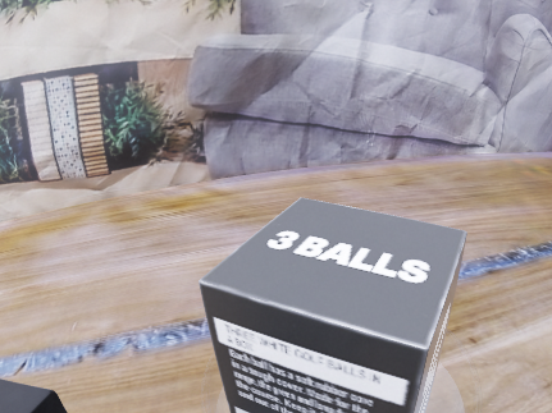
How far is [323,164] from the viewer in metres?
0.536

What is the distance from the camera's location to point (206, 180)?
50.4cm

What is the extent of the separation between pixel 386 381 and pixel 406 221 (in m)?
0.042

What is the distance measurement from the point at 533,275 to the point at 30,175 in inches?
20.85

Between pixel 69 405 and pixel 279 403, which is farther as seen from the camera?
pixel 69 405

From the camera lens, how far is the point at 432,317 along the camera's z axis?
0.202ft

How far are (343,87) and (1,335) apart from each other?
0.446 metres

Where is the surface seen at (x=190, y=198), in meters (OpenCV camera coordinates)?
(-0.095, -0.010, 0.457)

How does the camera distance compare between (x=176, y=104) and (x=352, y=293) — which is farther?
(x=176, y=104)

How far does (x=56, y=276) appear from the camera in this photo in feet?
1.083

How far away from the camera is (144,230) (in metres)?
0.394

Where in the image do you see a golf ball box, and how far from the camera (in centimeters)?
[365, 306], 6.6 centimeters

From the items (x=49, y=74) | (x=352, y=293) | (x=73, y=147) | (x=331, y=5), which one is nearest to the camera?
(x=352, y=293)

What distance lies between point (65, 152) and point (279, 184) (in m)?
0.251

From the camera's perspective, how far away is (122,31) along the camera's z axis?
391mm

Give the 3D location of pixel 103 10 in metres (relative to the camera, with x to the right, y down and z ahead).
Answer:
(-0.182, -0.205, 0.378)

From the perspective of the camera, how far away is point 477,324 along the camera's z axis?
0.790ft

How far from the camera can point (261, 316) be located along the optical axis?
0.233 ft
